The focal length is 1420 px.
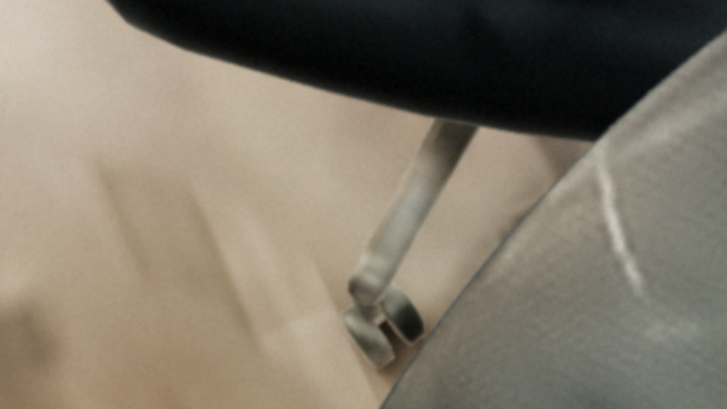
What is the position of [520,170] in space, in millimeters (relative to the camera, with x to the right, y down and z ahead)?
(127, -28, 1147)

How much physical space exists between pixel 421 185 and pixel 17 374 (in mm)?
354

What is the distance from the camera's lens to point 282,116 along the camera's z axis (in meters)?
1.182

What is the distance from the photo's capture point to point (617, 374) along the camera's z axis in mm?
359

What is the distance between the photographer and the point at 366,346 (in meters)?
1.058

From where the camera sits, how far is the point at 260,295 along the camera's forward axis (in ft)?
3.705

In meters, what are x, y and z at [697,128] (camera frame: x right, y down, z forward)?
(0.091, -0.021, 0.381)

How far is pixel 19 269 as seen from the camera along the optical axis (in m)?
1.155

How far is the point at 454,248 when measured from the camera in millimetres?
1129

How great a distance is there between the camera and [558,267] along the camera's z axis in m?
0.371

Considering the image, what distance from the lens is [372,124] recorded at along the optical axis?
1173mm

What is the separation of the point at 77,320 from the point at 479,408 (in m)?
0.816

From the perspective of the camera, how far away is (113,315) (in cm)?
113.4

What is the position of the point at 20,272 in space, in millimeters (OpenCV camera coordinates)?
(-269, 54, 1154)
